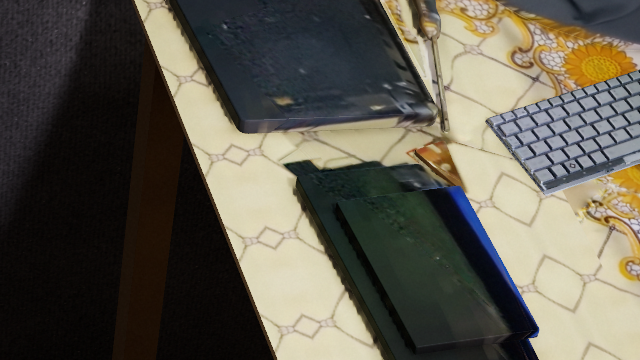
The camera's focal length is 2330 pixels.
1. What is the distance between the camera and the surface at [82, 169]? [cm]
263 cm
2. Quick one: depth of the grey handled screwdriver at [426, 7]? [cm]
240 cm
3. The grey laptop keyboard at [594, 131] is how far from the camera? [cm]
232 cm
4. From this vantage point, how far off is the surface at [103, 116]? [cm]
257 cm
